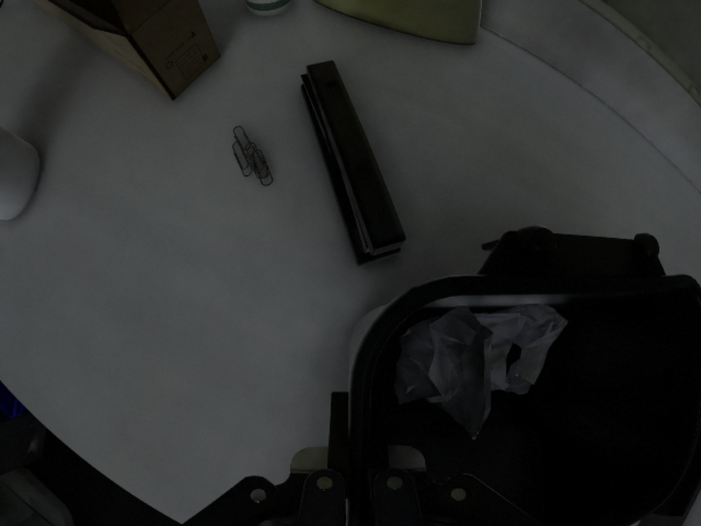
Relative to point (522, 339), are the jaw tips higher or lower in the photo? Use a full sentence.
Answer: The jaw tips are lower in the photo.
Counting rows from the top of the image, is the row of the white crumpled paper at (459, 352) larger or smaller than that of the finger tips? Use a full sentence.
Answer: The row number is smaller for the white crumpled paper at (459, 352).
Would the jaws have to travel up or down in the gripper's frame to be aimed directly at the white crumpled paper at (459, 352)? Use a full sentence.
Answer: In the gripper's own frame, the vertical direction toward the white crumpled paper at (459, 352) is down.
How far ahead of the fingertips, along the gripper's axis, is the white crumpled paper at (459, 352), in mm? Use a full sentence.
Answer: The remaining forward travel before the fingers are even with the white crumpled paper at (459, 352) is 86 mm.
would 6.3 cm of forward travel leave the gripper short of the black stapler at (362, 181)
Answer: Yes
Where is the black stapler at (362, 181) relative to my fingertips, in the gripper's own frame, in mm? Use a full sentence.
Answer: Measured from the fingertips in the gripper's frame, the black stapler at (362, 181) lies 5 mm right, 71 mm up and 128 mm forward.
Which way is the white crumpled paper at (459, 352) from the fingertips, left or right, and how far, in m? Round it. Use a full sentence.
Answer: The lateral shift required before the jaws line up with the white crumpled paper at (459, 352) is 0.07 m right.
